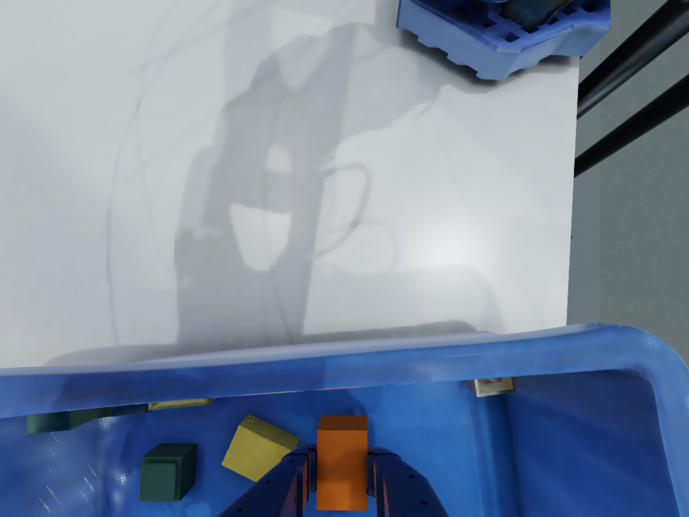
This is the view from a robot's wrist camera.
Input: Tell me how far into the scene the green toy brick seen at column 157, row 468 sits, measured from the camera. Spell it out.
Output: one hundred seven millimetres
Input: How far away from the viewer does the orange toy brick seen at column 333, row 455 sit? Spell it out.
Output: eighty-five millimetres
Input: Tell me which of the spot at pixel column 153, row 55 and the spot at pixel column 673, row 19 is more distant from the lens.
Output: the spot at pixel column 153, row 55
